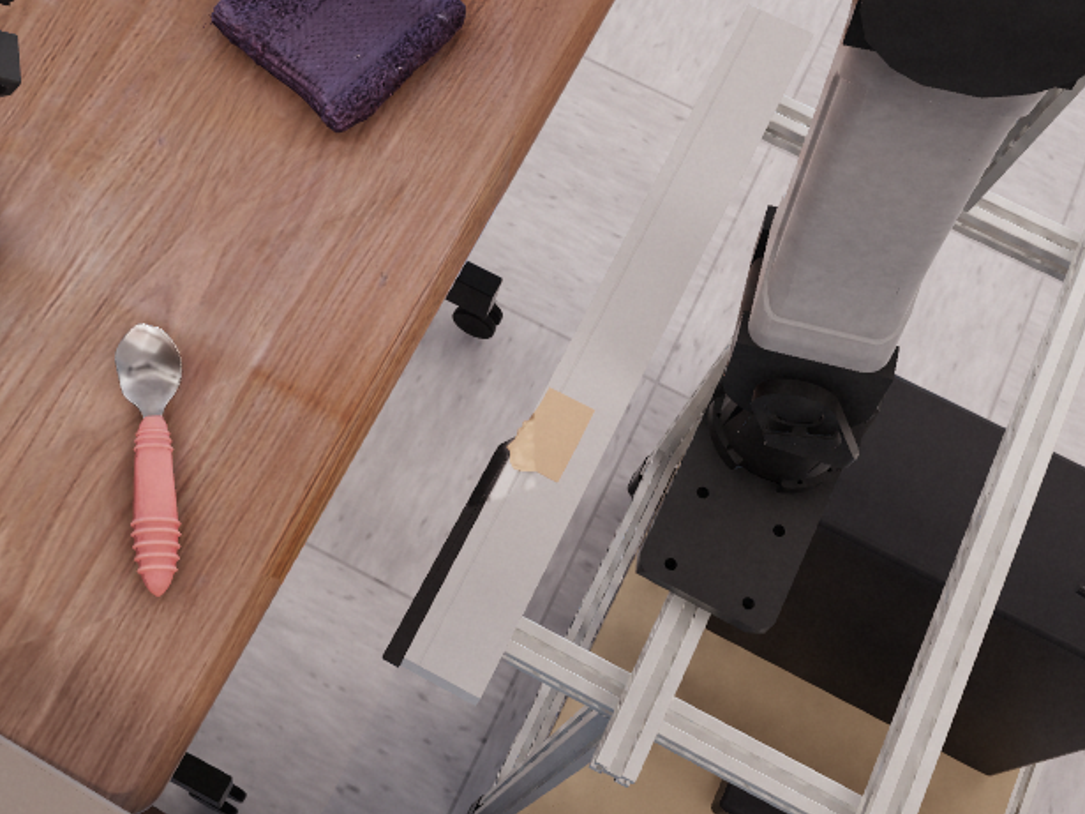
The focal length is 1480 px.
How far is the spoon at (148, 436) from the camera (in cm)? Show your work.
Real span ≈ 13.3 cm
Edge pixels: (148, 325), (148, 587)
Span in the image = 587 - 325 = 262 px
Distance from the camera = focal length * real span / span in the image = 1480 * 13.3 / 262 = 75.1 cm
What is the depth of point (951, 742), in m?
1.14
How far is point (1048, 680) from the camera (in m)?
0.95
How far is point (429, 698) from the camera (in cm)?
131.6
